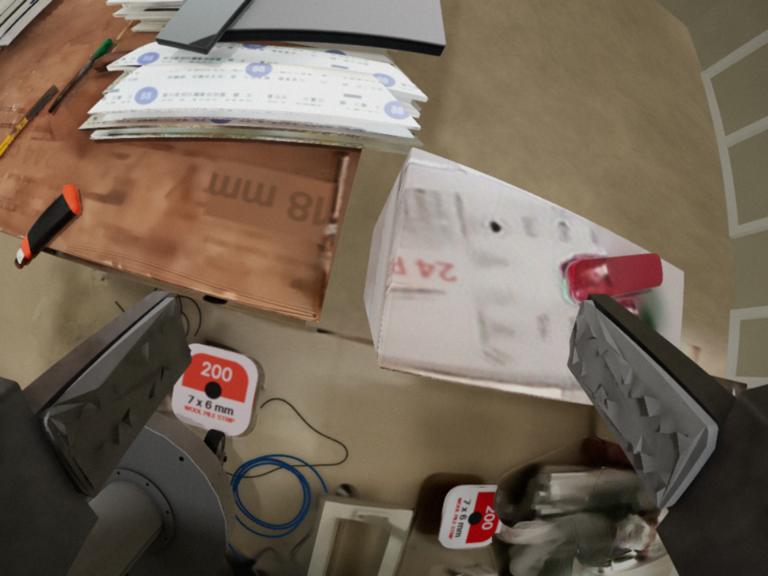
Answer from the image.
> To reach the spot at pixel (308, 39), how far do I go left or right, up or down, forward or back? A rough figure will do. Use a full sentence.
Using the gripper's own axes, the move from the fingertips to the spot at pixel (308, 39) is 9 centimeters to the left, 16 centimeters up and 37 centimeters forward.
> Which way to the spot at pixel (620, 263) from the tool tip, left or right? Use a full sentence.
Relative to the gripper, the spot at pixel (620, 263) is on the right.
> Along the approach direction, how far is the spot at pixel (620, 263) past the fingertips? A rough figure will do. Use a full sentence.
The remaining forward travel before the fingers are even with the spot at pixel (620, 263) is 33 centimeters.
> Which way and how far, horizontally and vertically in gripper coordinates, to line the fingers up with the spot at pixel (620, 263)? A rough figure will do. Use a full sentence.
The alignment correction needed for the spot at pixel (620, 263) in the gripper's frame is 29 centimeters to the right and 9 centimeters down.
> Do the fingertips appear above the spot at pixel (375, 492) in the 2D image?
Yes.
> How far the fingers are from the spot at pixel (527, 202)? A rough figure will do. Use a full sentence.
The spot at pixel (527, 202) is located 39 centimeters from the end effector's fingertips.
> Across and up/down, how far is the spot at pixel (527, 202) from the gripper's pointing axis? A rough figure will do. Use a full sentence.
The alignment correction needed for the spot at pixel (527, 202) in gripper coordinates is 16 centimeters to the right and 3 centimeters down.
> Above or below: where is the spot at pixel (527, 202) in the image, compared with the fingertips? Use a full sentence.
The spot at pixel (527, 202) appears above the fingertips in the image.
